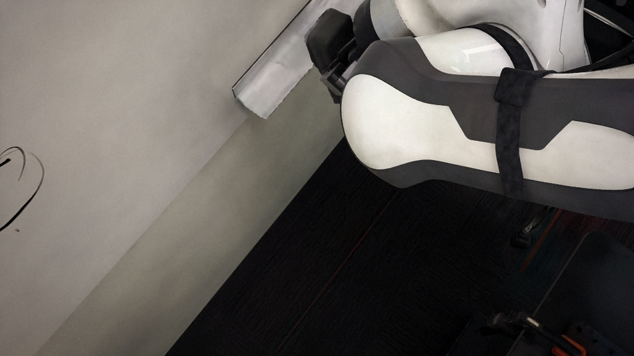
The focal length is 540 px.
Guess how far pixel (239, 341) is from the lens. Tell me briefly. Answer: From the viewpoint of this photo, pixel (239, 341) is 58.8 inches away.
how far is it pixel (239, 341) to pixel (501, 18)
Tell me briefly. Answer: distance from pixel (239, 341) to pixel (501, 18) is roughly 51.4 inches
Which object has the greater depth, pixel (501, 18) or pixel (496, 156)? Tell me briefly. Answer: Comparing pixel (501, 18) with pixel (496, 156), the object at greater depth is pixel (501, 18).
